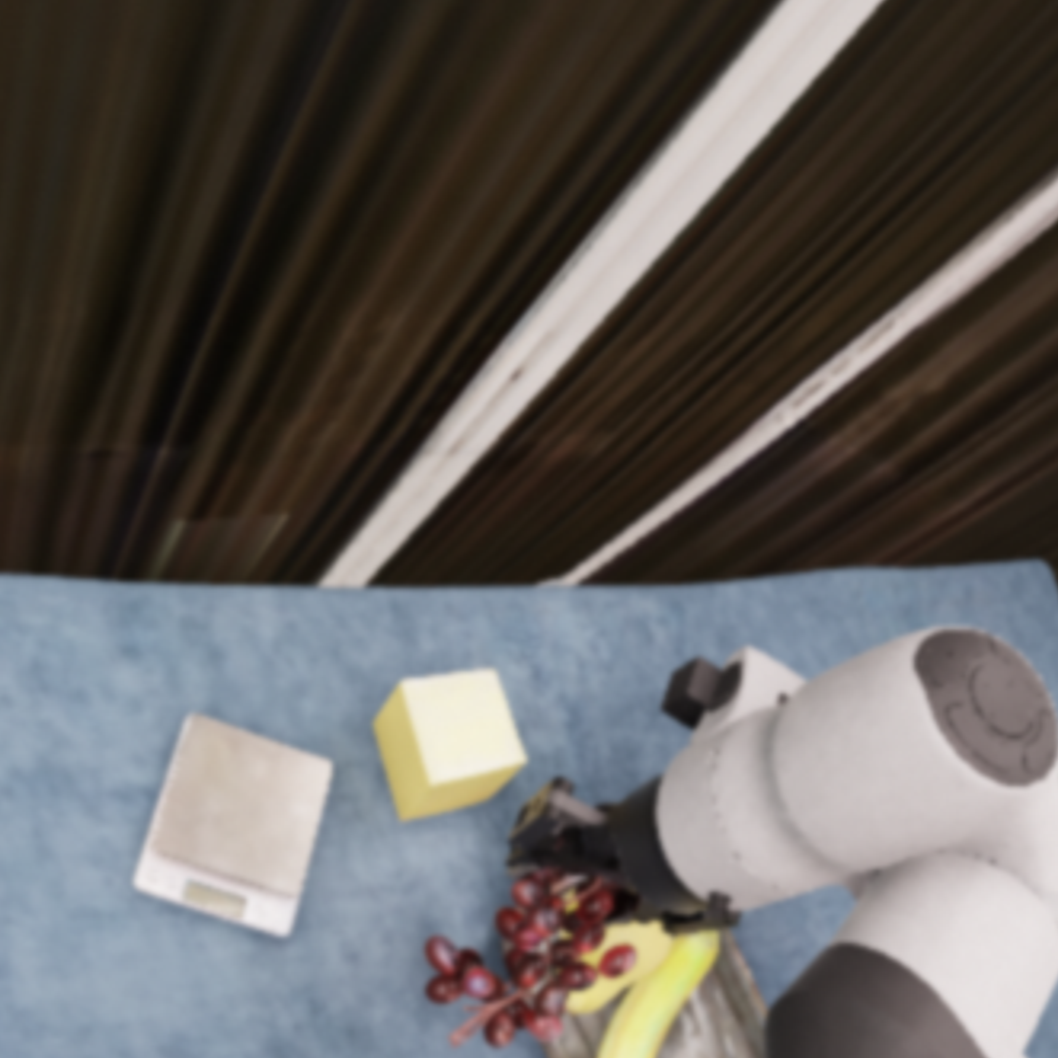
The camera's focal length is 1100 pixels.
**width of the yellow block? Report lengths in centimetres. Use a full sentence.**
The width across the yellow block works out to 9.0 centimeters.

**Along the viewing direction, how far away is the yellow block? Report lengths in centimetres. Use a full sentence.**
The z-distance from the camera to the yellow block is 69.8 centimeters.

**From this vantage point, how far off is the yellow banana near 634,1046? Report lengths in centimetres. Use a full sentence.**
The estimated depth of the yellow banana near 634,1046 from the camera is 66.3 centimeters.

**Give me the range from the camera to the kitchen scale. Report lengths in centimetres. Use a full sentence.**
The camera sees the kitchen scale at a depth of 67.9 centimeters.

